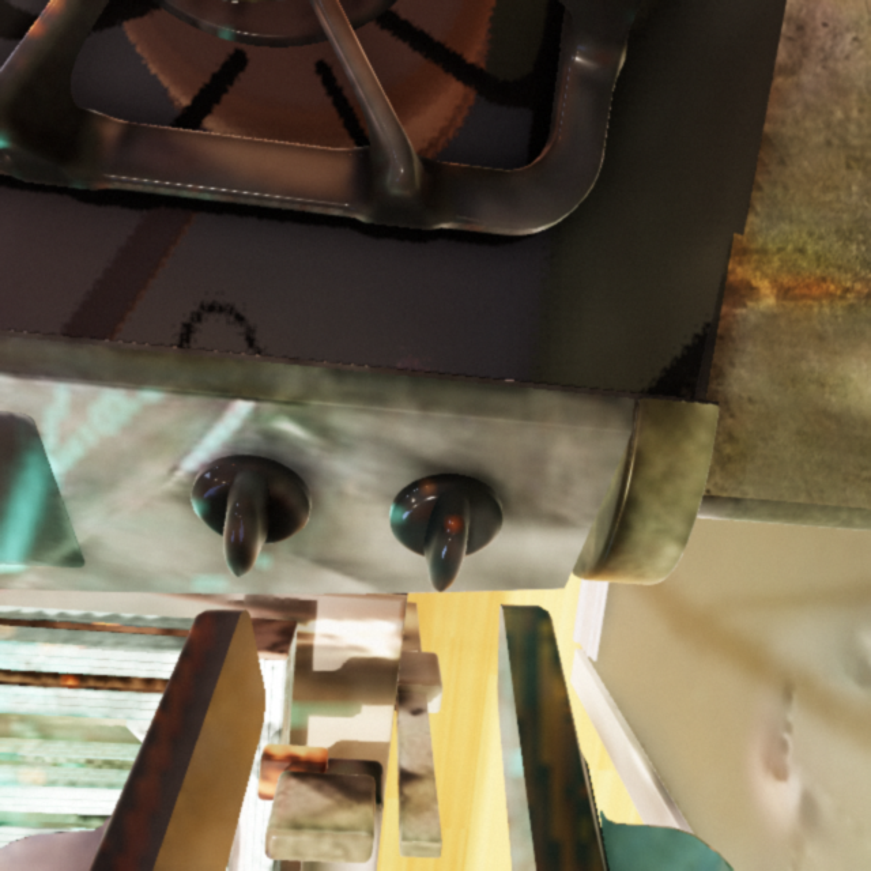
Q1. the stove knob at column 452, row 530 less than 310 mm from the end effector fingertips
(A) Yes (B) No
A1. A

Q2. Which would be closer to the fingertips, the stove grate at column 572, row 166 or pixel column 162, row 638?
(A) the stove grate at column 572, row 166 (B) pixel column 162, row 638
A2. A

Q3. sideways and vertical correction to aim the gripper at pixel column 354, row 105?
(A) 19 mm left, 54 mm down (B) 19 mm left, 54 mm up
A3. B

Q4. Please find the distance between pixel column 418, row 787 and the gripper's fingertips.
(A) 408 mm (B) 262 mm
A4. B

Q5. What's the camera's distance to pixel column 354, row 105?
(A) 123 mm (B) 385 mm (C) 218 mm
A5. C

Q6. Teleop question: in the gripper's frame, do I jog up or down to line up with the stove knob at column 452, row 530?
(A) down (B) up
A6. A

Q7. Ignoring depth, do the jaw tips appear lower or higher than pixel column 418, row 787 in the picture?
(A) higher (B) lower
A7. A

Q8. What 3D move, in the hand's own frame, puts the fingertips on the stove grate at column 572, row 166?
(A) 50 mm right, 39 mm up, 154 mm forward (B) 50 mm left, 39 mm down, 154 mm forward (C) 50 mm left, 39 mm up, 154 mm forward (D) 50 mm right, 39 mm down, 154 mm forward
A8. A

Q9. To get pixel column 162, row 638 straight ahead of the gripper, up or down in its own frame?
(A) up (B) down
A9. B

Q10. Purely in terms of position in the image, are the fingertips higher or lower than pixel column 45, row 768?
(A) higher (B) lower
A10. A

